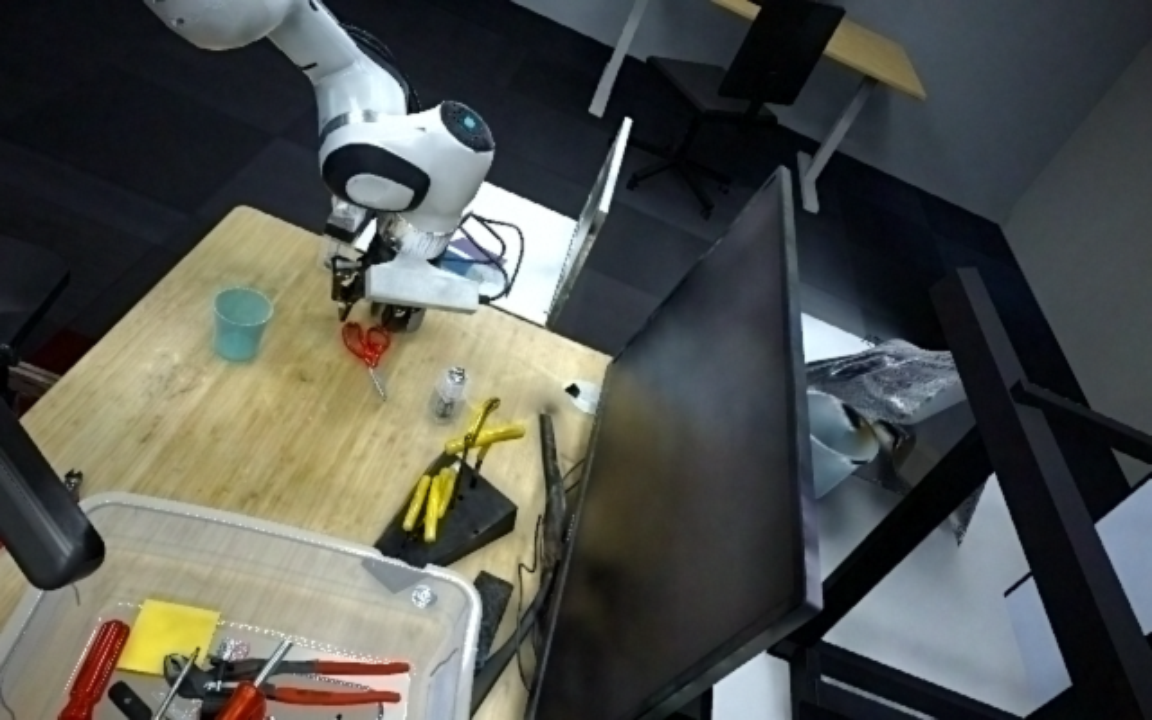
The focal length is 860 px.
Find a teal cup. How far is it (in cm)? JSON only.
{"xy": [231, 326], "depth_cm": 114.1}
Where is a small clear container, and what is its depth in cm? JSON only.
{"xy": [456, 386], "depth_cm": 121.0}
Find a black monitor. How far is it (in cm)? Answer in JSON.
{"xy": [681, 409], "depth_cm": 98.3}
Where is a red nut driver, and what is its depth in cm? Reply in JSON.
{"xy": [85, 686], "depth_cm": 80.2}
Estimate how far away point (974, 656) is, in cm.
122.0
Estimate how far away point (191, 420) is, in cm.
109.9
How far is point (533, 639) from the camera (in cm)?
104.8
